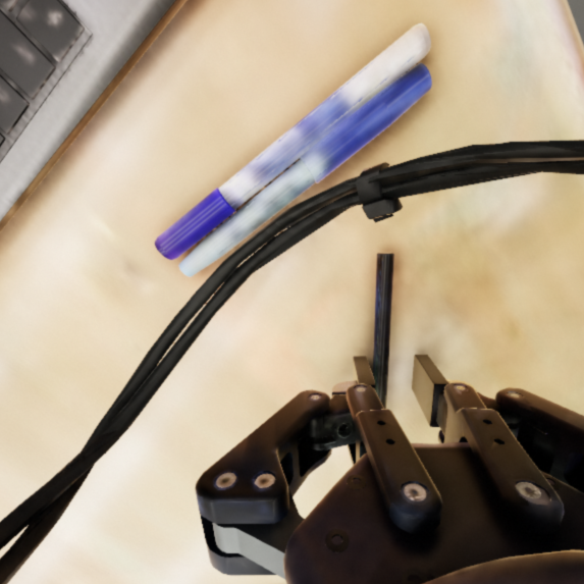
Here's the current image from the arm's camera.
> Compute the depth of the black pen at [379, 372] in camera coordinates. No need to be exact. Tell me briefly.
Somewhere near 15 cm.
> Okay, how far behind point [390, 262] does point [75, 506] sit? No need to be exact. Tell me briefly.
Roughly 6 cm.
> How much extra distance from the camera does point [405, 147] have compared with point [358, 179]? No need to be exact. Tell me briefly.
6 cm more distance.
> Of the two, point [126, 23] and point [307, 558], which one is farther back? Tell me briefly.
Point [126, 23].
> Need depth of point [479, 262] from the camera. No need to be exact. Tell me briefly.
Its depth is about 14 cm.
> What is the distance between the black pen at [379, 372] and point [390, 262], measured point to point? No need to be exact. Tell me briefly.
The distance is about 6 cm.
